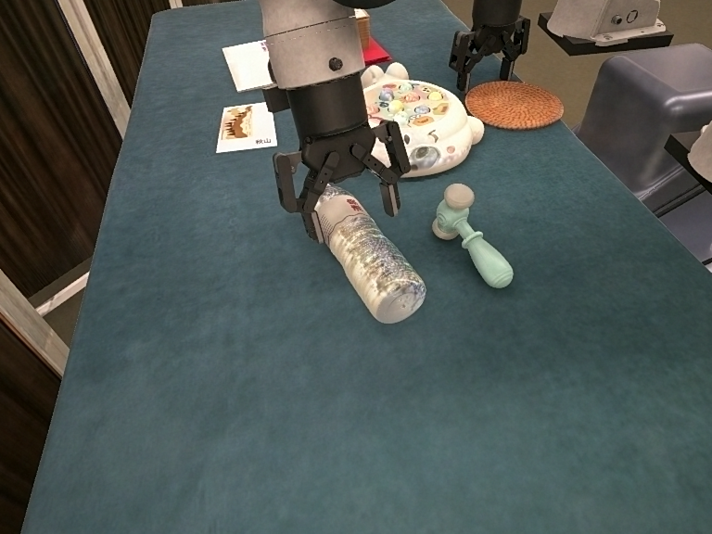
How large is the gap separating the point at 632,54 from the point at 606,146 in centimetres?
16.4

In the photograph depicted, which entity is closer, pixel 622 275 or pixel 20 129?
pixel 622 275

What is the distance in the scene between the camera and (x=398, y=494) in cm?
38.2

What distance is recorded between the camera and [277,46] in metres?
0.42

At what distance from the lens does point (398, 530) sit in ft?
1.20

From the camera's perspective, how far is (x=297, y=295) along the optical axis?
53.2 centimetres

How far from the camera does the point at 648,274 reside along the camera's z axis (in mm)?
530

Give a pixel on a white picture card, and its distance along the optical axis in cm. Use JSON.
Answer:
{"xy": [257, 130], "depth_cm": 77.5}

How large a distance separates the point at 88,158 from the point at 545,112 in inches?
48.04

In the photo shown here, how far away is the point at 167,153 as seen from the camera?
29.39 inches

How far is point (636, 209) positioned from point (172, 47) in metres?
0.97

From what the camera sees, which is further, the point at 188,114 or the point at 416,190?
the point at 188,114

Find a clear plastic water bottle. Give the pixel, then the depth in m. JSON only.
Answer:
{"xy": [361, 235], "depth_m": 0.511}

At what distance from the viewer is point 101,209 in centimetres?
143.9

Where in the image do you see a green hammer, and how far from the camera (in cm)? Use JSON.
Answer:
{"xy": [444, 223], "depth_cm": 55.1}

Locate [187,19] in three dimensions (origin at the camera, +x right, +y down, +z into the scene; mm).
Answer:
(-414, -607, 1155)

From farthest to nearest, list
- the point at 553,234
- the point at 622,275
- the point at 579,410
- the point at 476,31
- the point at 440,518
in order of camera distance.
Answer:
the point at 476,31
the point at 553,234
the point at 622,275
the point at 579,410
the point at 440,518

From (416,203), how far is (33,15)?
1.08 m

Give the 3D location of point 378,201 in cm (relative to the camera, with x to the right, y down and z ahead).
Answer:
(3.1, -8.9, 64.0)

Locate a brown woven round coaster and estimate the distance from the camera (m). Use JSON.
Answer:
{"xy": [500, 102], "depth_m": 0.797}

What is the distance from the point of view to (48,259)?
4.478ft
